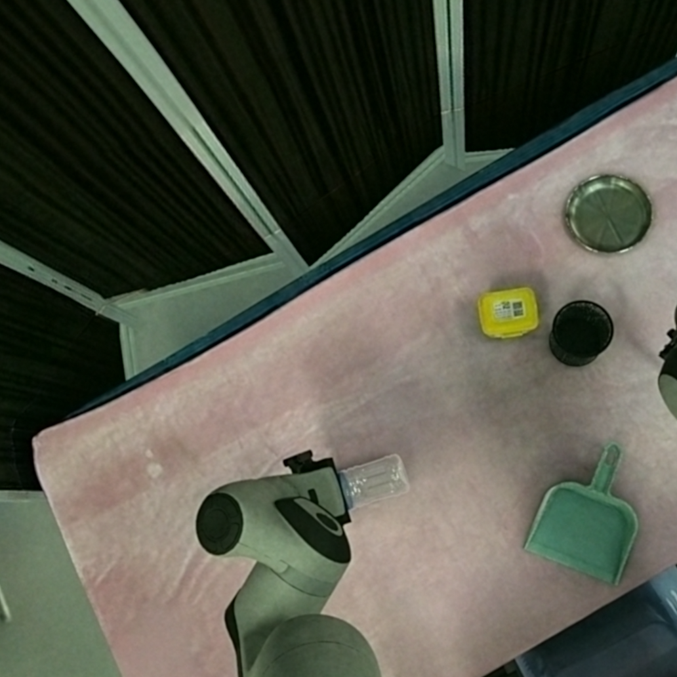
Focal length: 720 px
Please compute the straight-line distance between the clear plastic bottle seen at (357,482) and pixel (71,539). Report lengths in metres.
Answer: About 0.53 m, straight-line.
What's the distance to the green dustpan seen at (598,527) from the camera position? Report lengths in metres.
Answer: Its depth is about 1.12 m.
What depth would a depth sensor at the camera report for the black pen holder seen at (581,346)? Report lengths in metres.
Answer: The depth is 1.17 m.
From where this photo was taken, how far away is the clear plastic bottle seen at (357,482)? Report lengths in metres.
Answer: About 1.14 m from the camera.
